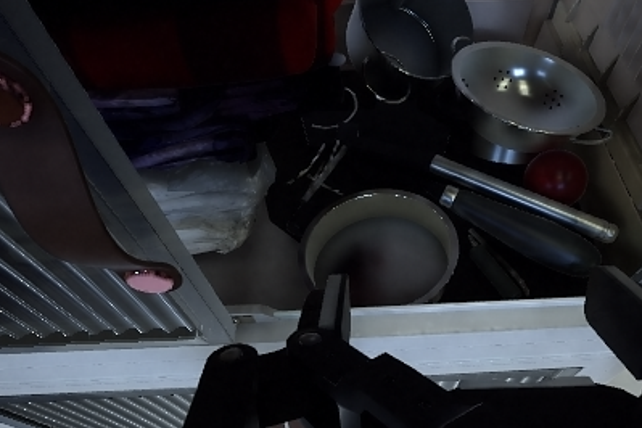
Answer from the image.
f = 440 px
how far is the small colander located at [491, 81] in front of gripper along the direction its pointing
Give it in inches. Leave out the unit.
7.4
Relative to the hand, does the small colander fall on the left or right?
right
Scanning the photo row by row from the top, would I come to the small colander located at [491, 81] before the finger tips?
yes
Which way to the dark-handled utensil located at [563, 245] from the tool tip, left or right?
right
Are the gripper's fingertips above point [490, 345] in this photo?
yes
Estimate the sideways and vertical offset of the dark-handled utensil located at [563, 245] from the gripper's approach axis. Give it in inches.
right 3.0, down 0.7
